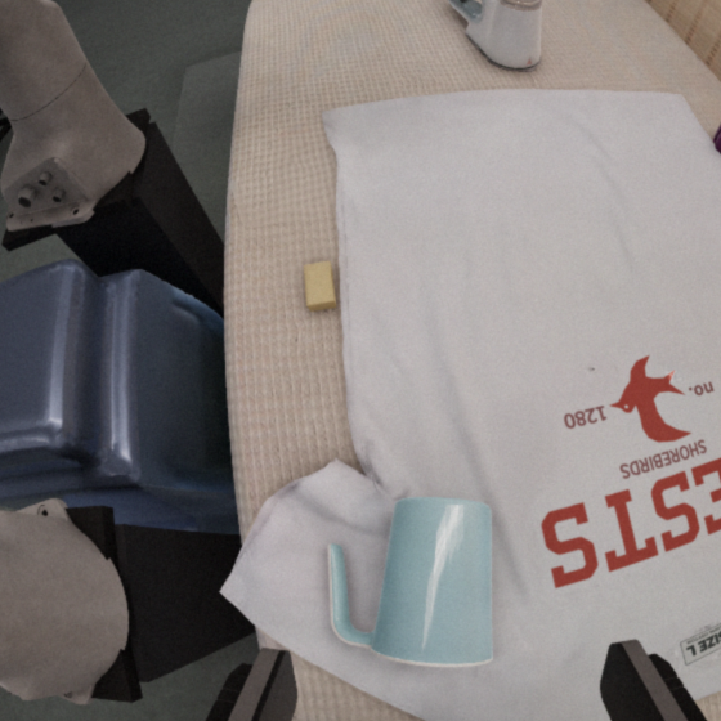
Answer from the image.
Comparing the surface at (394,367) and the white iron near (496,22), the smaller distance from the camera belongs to the surface at (394,367).
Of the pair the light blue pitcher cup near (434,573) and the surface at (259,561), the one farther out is the surface at (259,561).
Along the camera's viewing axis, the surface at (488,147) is four hundred sixty-two millimetres out.
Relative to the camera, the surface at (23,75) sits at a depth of three hundred thirty millimetres.
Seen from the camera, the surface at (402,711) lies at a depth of two hundred ninety-one millimetres.
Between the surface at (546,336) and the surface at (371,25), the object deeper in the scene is the surface at (371,25).
